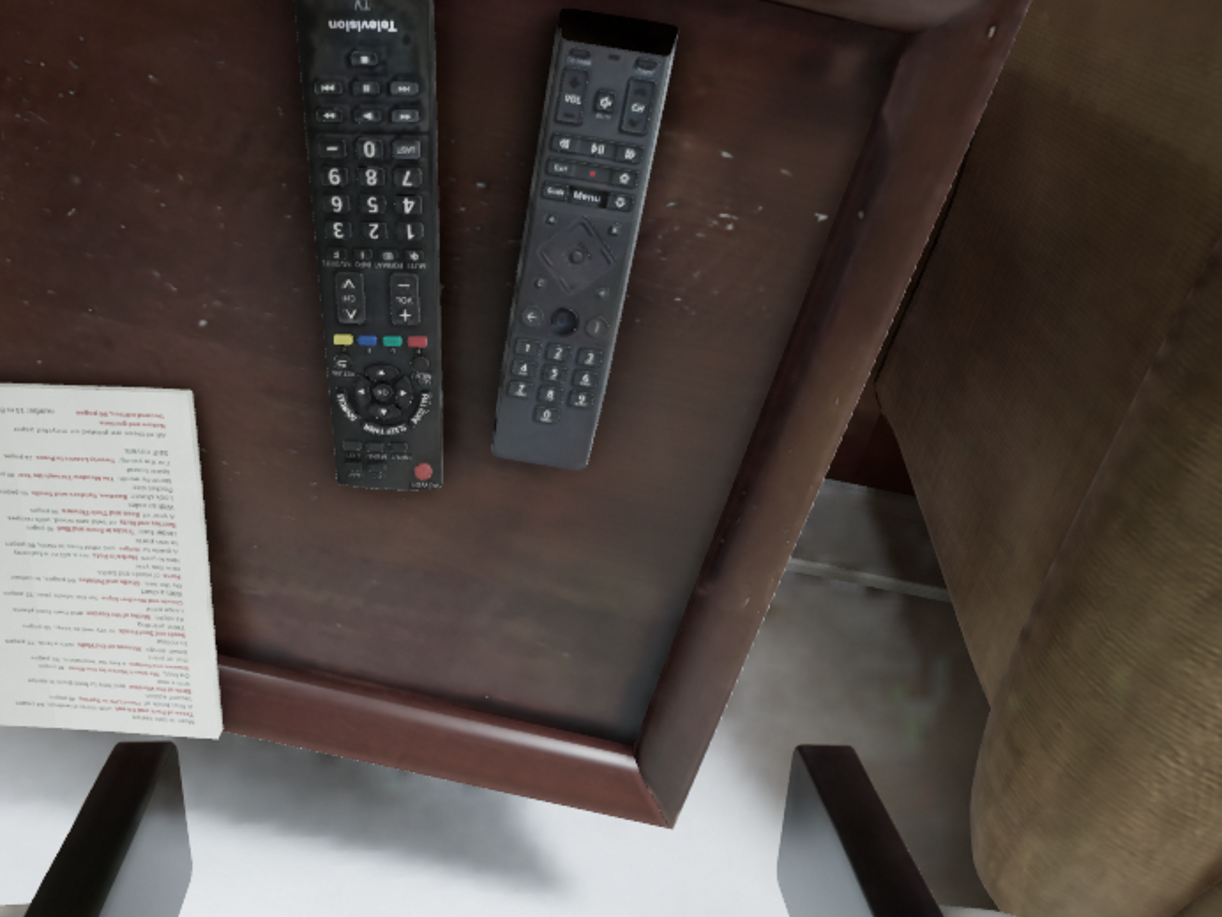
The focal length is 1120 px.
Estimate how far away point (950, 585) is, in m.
0.878
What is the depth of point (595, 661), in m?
0.590
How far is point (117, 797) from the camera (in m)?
0.125
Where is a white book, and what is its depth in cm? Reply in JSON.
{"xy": [110, 506], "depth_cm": 54.7}
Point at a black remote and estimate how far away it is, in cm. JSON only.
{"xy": [387, 156], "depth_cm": 43.7}
